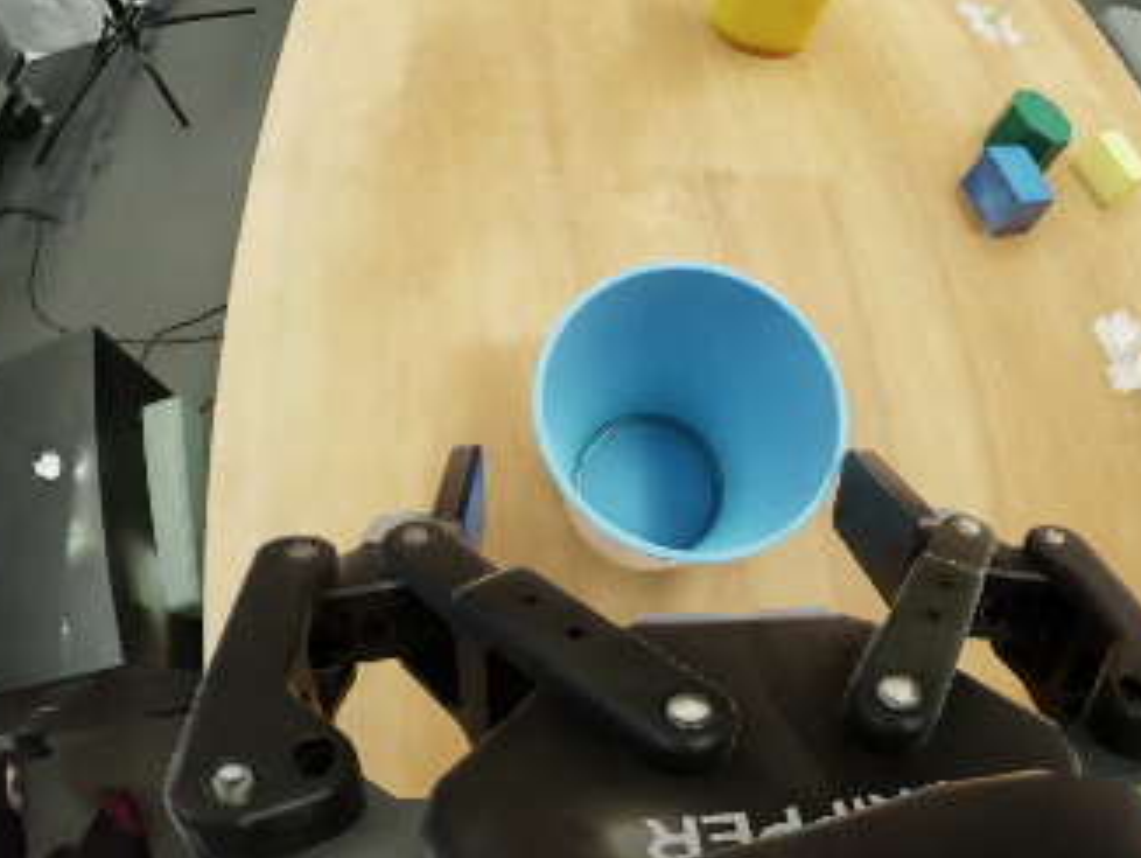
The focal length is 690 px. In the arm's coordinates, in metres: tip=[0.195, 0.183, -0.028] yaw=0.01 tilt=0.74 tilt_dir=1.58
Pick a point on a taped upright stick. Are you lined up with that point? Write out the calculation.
Taped upright stick: at (1132, 372)
Spot straight below the gripper: (628, 518)
Error right in the image ≈ 0.261 m
Error up in the image ≈ 0.063 m
Image right, in the arm's axes = (cos(yaw), sin(yaw)) = (cos(0.01), sin(0.01)) = (1.000, 0.010)
Image up, in the arm's axes = (-sin(yaw), cos(yaw)) = (-0.010, 1.000)
Move = error right × image right + error up × image up = 0.261 × (1.000, 0.010) + 0.063 × (-0.010, 1.000) = (0.260, 0.066) m
Target = tip + move = (0.195, 0.183) + (0.260, 0.066) = (0.455, 0.249) m
Distance to move = √(0.260² + 0.066²) = 0.268 m
Lined up (within 0.02 m)? 0.268 ≥ 0.02, so no
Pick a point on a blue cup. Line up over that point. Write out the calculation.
Blue cup: at (708, 429)
Spot straight below the gripper: (628, 518)
Error right in the image ≈ 0.027 m
Error up in the image ≈ 0.030 m
Image right, in the arm's axes = (cos(yaw), sin(yaw)) = (cos(0.01), sin(0.01)) = (1.000, 0.010)
Image up, in the arm's axes = (-sin(yaw), cos(yaw)) = (-0.010, 1.000)
Move = error right × image right + error up × image up = 0.027 × (1.000, 0.010) + 0.030 × (-0.010, 1.000) = (0.027, 0.030) m
Target = tip + move = (0.195, 0.183) + (0.027, 0.030) = (0.222, 0.213) m
Distance to move = √(0.027² + 0.030²) = 0.040 m
Lined up to begin with (within 0.02 m)? 0.040 ≥ 0.02, so no
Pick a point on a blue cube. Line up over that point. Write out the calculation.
Blue cube: at (1002, 194)
Spot straight below the gripper: (628, 518)
Error right in the image ≈ 0.185 m
Error up in the image ≈ 0.144 m
Image right, in the arm's axes = (cos(yaw), sin(yaw)) = (cos(0.01), sin(0.01)) = (1.000, 0.010)
Image up, in the arm's axes = (-sin(yaw), cos(yaw)) = (-0.010, 1.000)
Move = error right × image right + error up × image up = 0.185 × (1.000, 0.010) + 0.144 × (-0.010, 1.000) = (0.184, 0.146) m
Target = tip + move = (0.195, 0.183) + (0.184, 0.146) = (0.379, 0.329) m
Distance to move = √(0.184² + 0.146²) = 0.235 m
Lined up to begin with (within 0.02 m)? 0.235 ≥ 0.02, so no
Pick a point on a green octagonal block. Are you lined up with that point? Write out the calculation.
Green octagonal block: at (1041, 138)
Spot straight below the gripper: (628, 518)
Error right in the image ≈ 0.219 m
Error up in the image ≈ 0.178 m
Image right, in the arm's axes = (cos(yaw), sin(yaw)) = (cos(0.01), sin(0.01)) = (1.000, 0.010)
Image up, in the arm's axes = (-sin(yaw), cos(yaw)) = (-0.010, 1.000)
Move = error right × image right + error up × image up = 0.219 × (1.000, 0.010) + 0.178 × (-0.010, 1.000) = (0.217, 0.180) m
Target = tip + move = (0.195, 0.183) + (0.217, 0.180) = (0.412, 0.363) m
Distance to move = √(0.217² + 0.180²) = 0.282 m
Lined up (within 0.02 m)? 0.282 ≥ 0.02, so no
